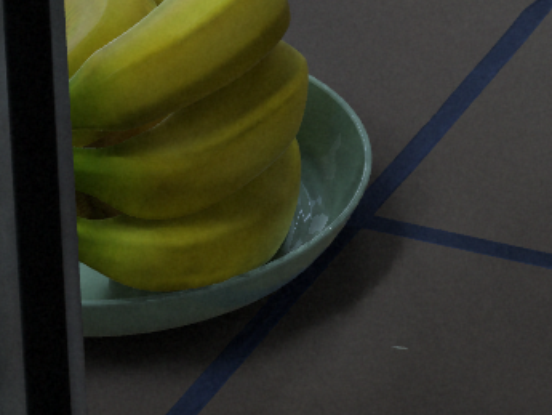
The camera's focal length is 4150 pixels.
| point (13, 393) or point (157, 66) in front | Point (13, 393) |
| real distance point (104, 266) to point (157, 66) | 7 cm |
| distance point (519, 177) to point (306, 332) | 13 cm |
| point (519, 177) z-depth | 155 cm |
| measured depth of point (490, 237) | 152 cm |
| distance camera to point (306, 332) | 146 cm |
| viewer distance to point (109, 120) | 139 cm |
